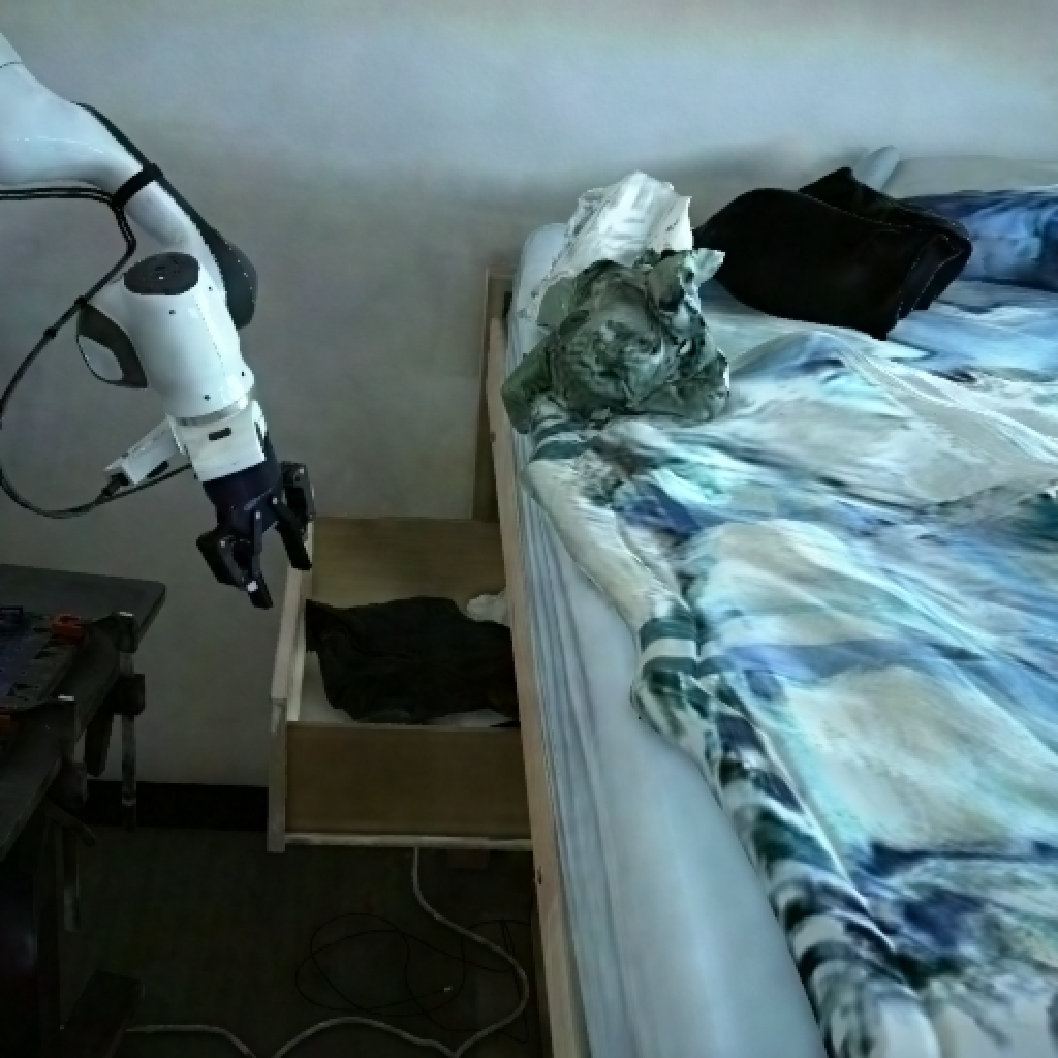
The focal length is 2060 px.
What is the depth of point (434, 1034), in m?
2.886
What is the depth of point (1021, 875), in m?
1.339
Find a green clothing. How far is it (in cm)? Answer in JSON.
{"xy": [618, 352], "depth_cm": 206.2}
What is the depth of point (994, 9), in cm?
284.9
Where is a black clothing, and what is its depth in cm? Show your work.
Pixel: (790, 269)
Edges: (729, 203), (931, 302)
Apparent size = sqrt((931 - 729)^2 + (302 - 203)^2) = 225 px
Real size: about 26.5 cm
Distance from the camera = focal length * real size / apparent size = 2060 * 26.5 / 225 = 242.6 cm
